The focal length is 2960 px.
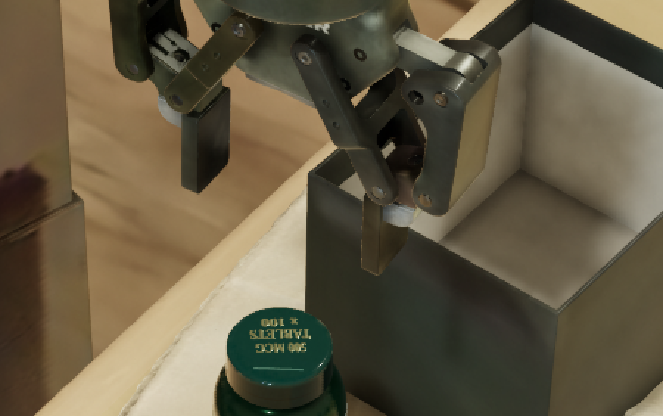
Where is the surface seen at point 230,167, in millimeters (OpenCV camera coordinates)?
(-83, -33, 2440)

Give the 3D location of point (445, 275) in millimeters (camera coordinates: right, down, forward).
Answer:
(43, 26, 1125)

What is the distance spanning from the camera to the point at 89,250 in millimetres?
2369

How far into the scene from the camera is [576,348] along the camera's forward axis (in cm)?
112.4

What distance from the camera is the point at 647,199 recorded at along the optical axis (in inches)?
49.55

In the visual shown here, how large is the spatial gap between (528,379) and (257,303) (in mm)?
163

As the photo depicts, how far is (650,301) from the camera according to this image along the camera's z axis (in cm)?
116.4

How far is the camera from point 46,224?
1.789 meters

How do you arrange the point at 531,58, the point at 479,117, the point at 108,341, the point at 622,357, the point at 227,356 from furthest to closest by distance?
1. the point at 108,341
2. the point at 531,58
3. the point at 622,357
4. the point at 227,356
5. the point at 479,117

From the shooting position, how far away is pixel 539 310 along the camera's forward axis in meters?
1.100

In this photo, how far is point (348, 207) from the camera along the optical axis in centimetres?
114.2

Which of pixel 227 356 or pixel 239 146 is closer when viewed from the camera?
pixel 227 356

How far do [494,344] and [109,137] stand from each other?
1362 mm

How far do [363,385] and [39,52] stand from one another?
0.559 m

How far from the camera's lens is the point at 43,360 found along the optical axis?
186.3 cm

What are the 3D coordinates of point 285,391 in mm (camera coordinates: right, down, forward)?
(-17, 67, 1077)

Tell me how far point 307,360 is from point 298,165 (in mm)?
1364

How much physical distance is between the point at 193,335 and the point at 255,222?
80 millimetres

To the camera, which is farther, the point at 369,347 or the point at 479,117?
the point at 369,347

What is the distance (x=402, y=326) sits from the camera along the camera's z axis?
1.161m

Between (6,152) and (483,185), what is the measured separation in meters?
0.524

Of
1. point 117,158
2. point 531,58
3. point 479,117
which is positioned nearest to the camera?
point 479,117

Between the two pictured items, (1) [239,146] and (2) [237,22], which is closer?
(2) [237,22]
